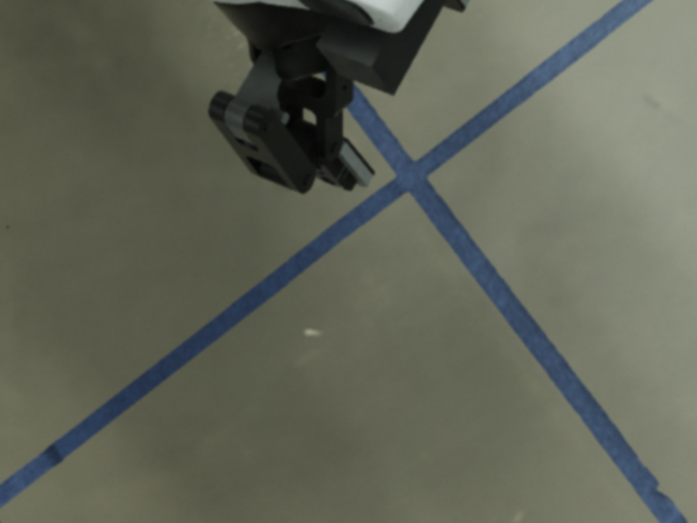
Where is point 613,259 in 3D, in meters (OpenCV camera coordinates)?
(0.113, -0.001, 1.726)

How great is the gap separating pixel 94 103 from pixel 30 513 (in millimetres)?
199

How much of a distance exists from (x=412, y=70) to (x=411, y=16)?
32.6 centimetres

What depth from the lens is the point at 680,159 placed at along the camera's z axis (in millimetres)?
1734

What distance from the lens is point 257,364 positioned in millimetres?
1764

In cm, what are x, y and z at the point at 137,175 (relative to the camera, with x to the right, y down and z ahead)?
(-9.5, -3.9, 182.5)

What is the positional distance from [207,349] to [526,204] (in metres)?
0.155

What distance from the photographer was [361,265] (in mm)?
1767

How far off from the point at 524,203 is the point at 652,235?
2.42 inches

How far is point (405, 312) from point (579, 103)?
119 millimetres

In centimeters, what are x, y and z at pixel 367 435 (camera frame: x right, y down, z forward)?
(0.8, 7.4, 173.2)

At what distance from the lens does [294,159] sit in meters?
1.587

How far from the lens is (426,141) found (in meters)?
1.781

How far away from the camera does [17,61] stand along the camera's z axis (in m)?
1.872

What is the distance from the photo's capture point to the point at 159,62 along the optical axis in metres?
1.845

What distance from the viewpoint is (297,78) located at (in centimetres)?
157.1

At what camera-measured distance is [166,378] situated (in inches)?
69.97
